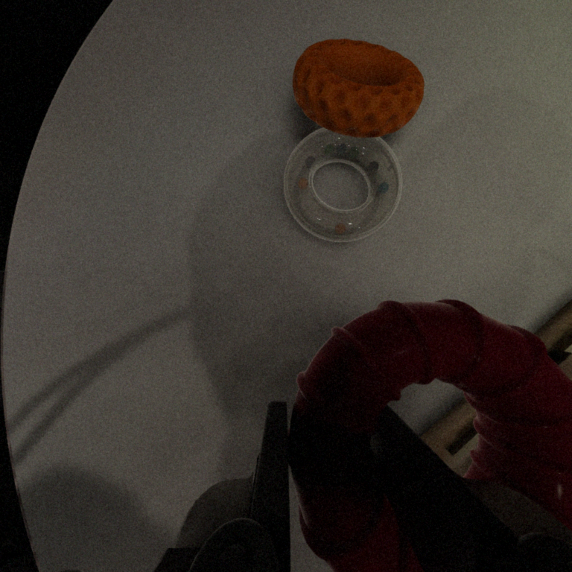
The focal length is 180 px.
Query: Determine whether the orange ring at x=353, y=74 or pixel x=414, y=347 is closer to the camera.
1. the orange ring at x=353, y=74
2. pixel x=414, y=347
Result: 2
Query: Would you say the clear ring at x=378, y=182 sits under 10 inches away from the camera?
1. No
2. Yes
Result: 2
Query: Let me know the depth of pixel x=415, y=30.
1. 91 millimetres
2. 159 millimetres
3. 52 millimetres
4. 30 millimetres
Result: 2
